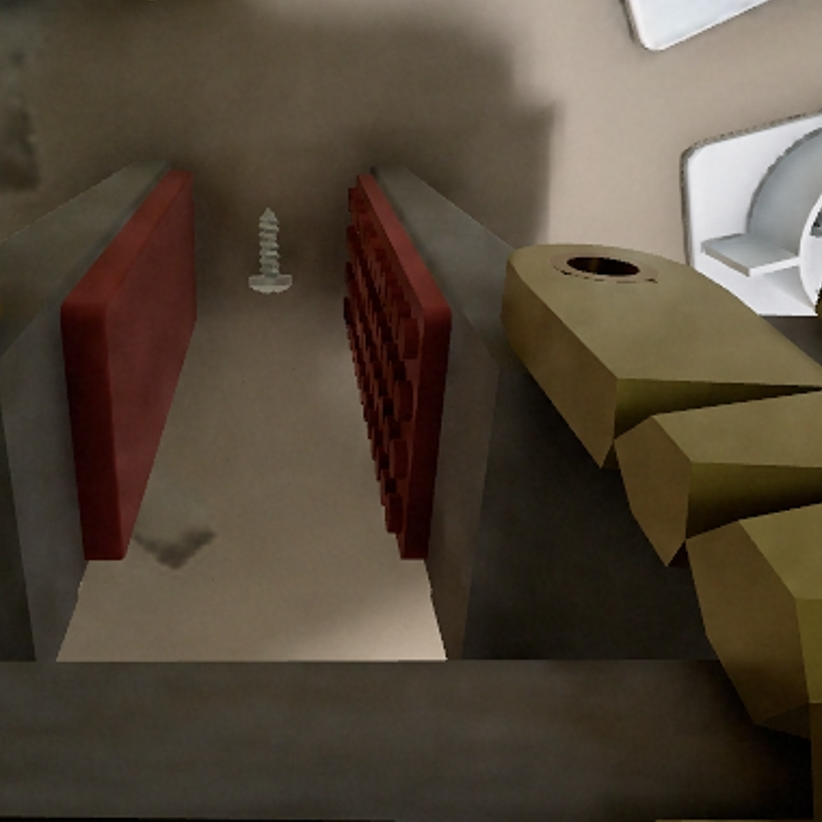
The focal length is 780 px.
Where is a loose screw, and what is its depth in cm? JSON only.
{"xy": [269, 247], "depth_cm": 10.7}
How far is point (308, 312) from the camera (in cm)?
11.5
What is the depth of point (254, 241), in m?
0.111
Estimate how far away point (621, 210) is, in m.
0.111
